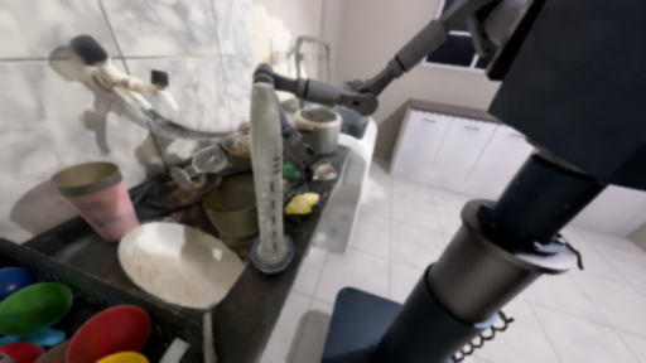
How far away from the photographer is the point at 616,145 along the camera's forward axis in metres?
0.174

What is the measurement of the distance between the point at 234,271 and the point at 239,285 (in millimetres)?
169

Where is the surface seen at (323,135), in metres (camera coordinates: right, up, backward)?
(0.003, 0.187, -0.825)

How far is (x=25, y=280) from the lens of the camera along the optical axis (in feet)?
1.011

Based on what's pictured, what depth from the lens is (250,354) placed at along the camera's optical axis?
1.023 ft

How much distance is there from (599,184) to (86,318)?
0.755 m

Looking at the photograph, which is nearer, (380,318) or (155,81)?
(155,81)

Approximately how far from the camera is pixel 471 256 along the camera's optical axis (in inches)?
14.66

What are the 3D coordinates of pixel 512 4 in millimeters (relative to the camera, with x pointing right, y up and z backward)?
(397, 370, -423)

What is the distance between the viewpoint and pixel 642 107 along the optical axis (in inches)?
6.40

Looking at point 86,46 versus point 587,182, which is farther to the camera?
point 86,46

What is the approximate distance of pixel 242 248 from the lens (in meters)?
0.591

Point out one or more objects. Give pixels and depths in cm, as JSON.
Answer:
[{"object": "white wall tap", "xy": [106, 80], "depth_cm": 42.6}, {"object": "translucent plastic tube", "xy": [266, 143], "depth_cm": 28.0}, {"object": "white dirty plate", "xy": [162, 252], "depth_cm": 47.7}, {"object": "clear glass goblet", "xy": [202, 158], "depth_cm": 65.8}]

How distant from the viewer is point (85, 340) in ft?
0.716

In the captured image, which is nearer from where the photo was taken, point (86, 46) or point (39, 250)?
point (86, 46)

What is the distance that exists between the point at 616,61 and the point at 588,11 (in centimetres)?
9.5

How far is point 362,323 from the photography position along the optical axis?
906mm

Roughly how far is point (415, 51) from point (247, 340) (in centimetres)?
71.9
